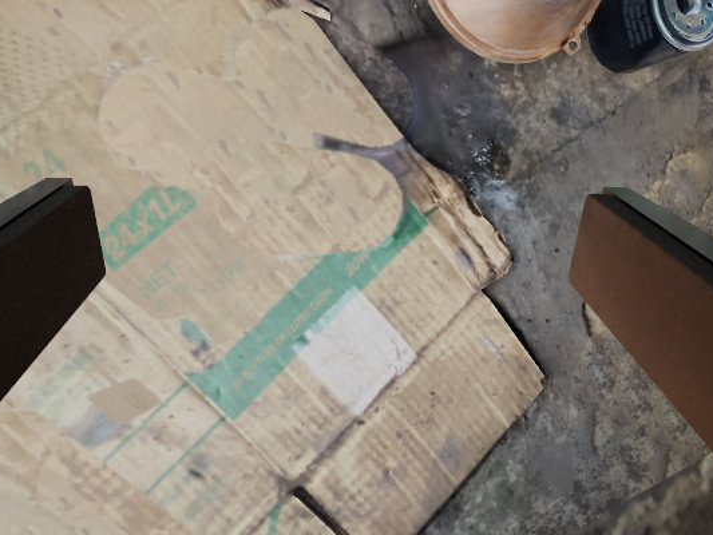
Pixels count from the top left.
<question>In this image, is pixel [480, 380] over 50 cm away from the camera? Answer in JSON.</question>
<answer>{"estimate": false}</answer>
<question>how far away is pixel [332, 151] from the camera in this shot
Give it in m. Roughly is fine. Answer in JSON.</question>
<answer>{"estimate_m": 0.35}</answer>
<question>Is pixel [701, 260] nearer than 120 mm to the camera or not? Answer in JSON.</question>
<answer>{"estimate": true}</answer>
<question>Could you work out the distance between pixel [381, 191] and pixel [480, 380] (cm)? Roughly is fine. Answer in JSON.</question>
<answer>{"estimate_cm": 16}</answer>
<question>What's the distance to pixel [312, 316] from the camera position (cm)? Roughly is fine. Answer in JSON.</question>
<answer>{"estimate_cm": 35}</answer>
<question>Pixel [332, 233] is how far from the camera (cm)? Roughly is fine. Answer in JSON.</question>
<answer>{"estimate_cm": 36}</answer>
